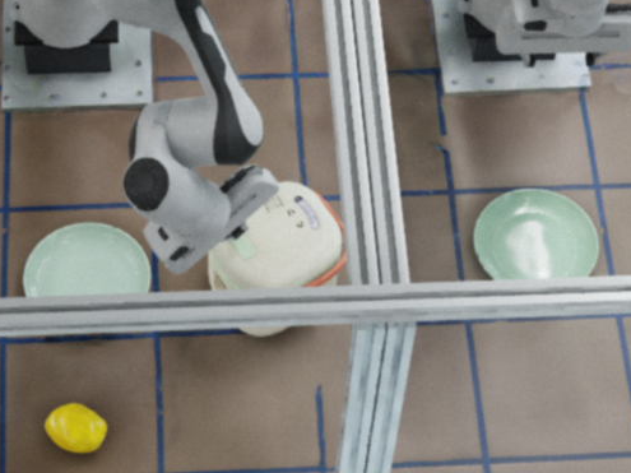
How far into the scene is the spot at pixel column 609, row 270, counting from the camera?
A: 3.14 m
B: 1.12 m
C: 1.58 m
D: 2.23 m
=> A
Let me know the depth of the yellow fruit at column 65, row 420.
A: 5.23 m
B: 2.91 m
=> B
How far does the spot at pixel column 56, row 116 lie from the point of view of this shot?
A: 3.24 m
B: 5.29 m
=> A
How much is the distance from the spot at pixel column 83, row 92 to the yellow fruit at column 65, row 420?
A: 0.62 m
B: 0.88 m
=> A
So how far away from us is the spot at pixel column 83, row 92 in this picture?
A: 3.26 m
B: 1.02 m
C: 1.83 m
D: 5.80 m
=> A
Please determine whether the spot at pixel column 348, row 258 is closer to the camera than the spot at pixel column 273, row 398.
A: Yes
B: No
=> A
The spot at pixel column 54, row 212 is less than 2.2 m from camera, true?
A: No
B: Yes
=> A
Give me the range from the camera to the spot at pixel column 213, row 408.
A: 0.89 m
B: 1.34 m
C: 2.00 m
D: 2.98 m
=> D
